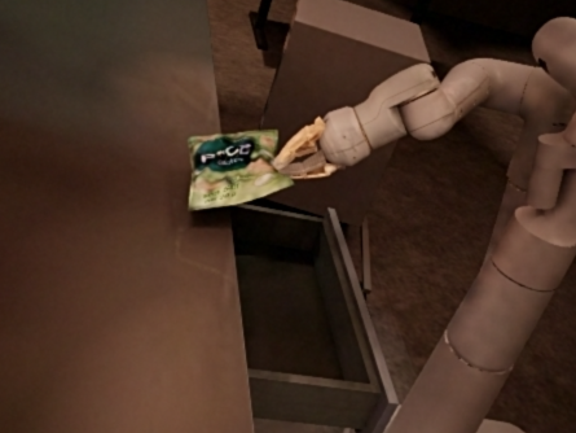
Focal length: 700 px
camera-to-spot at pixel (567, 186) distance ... 1.3m
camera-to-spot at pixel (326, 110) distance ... 2.6m
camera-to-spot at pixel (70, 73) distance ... 1.6m
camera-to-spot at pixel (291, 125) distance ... 2.6m
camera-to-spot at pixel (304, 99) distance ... 2.6m
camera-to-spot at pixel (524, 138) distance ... 1.4m
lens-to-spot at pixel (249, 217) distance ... 1.6m
